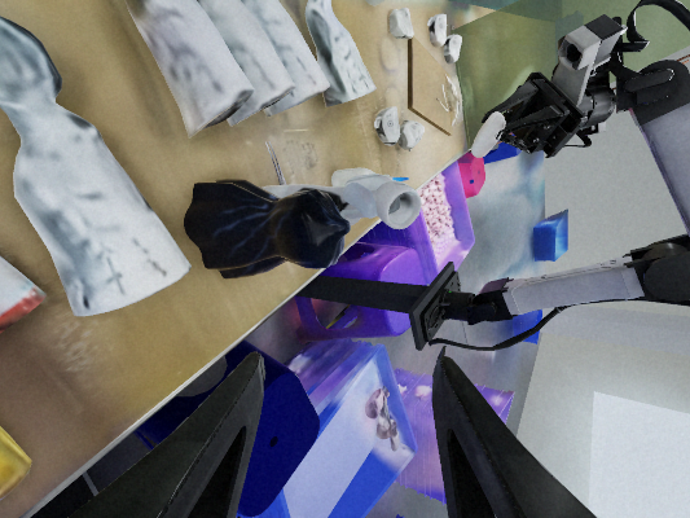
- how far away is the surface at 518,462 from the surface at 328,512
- 1276 millimeters
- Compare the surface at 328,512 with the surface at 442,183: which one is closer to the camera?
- the surface at 328,512
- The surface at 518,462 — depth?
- 58 millimeters
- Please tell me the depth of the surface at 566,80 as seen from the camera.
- 375 millimeters
